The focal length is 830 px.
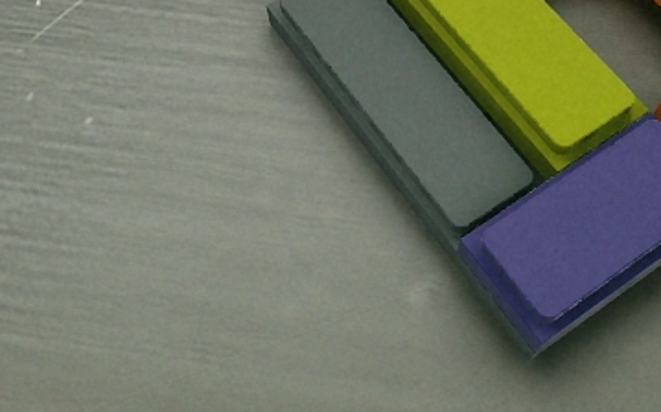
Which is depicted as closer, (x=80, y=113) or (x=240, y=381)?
(x=240, y=381)

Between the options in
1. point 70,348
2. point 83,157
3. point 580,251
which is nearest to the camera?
point 580,251

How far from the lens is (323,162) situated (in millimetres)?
240

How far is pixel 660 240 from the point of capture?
200 millimetres

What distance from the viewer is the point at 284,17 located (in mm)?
248

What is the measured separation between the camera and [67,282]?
23.1cm

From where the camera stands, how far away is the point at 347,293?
22.5cm

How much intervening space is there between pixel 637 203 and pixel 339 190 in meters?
0.08

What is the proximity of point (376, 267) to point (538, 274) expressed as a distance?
0.05m

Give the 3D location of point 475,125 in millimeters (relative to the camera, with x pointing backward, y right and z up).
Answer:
(-226, 40, 22)

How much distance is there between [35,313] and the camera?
0.23 m

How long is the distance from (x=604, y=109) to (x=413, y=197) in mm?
55

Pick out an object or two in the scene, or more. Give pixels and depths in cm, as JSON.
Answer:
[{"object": "green rectangular block", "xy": [501, 13], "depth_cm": 22.7}, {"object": "purple rectangular block", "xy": [588, 201], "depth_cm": 20.5}]

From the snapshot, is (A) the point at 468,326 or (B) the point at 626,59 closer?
(A) the point at 468,326

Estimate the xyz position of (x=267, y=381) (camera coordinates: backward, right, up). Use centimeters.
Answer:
(-21.8, -1.6, -4.5)

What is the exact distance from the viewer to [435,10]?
0.23m

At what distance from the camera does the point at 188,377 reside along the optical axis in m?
0.22
